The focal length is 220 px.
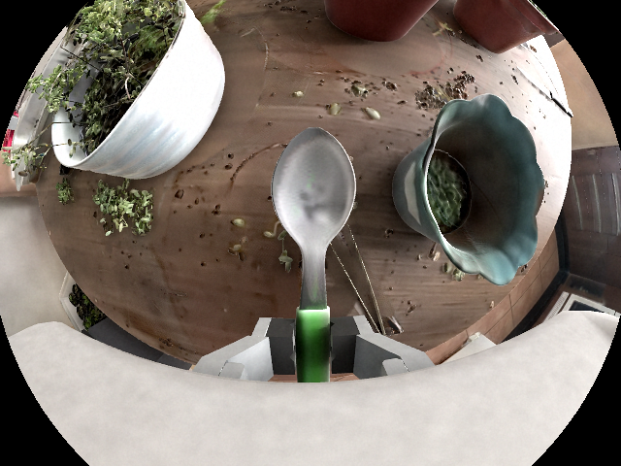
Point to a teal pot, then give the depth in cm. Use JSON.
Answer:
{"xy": [493, 217], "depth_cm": 14.5}

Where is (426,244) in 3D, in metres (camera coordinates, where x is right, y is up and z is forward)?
(0.112, -0.011, 0.194)

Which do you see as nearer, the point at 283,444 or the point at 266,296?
the point at 283,444

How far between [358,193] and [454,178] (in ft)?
0.321

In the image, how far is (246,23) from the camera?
167 mm

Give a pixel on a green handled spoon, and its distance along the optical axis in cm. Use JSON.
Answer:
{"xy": [315, 161], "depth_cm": 7.8}

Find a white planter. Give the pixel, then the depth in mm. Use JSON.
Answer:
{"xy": [139, 77], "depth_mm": 115}

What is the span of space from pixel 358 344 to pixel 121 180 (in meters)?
0.280

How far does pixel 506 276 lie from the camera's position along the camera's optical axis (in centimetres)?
10.4

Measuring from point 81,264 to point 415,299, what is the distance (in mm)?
439

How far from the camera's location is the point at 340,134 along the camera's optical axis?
0.184m

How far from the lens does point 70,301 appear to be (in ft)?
1.453

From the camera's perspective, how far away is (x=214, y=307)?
0.200 meters

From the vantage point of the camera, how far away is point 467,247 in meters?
0.141

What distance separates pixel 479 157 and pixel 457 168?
29mm

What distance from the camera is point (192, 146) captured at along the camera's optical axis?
0.556 feet

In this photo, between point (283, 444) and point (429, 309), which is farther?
point (429, 309)

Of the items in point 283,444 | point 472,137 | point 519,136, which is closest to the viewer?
point 283,444

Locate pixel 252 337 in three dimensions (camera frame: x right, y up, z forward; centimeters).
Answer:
(-1.9, -3.5, 6.7)

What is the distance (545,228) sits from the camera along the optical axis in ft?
0.636
